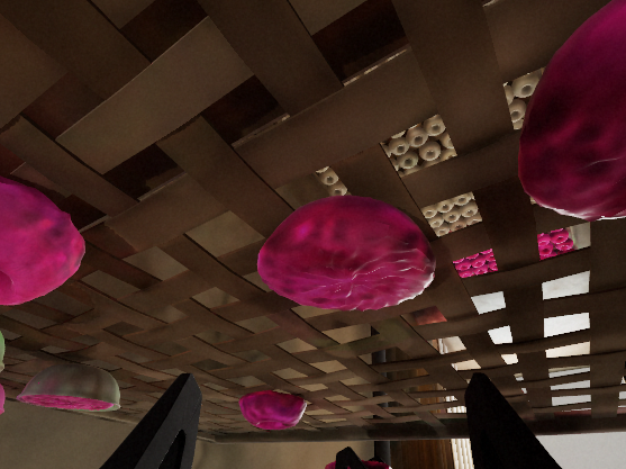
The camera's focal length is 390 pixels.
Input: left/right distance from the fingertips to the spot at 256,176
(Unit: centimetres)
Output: 2.5 centimetres left
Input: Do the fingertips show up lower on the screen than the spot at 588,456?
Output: no
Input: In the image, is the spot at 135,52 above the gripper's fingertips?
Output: yes
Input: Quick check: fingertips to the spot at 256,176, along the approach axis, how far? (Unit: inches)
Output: 1.9 inches
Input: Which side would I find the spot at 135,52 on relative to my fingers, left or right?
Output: left
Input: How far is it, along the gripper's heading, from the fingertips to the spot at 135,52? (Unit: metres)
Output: 0.041 metres
